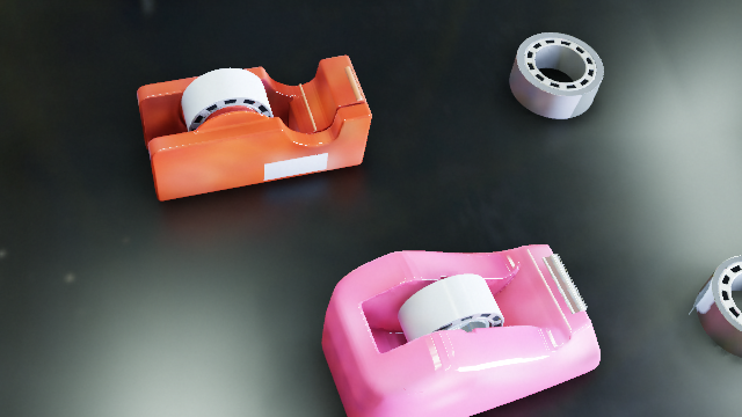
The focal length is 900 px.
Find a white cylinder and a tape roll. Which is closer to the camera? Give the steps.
White cylinder: at (473, 304), depth ≈ 31.3 cm
Tape roll: at (545, 53), depth ≈ 44.3 cm
Depths: 31.3 < 44.3
Answer: white cylinder
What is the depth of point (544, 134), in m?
0.427
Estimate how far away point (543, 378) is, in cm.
33.7
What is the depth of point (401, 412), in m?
0.311
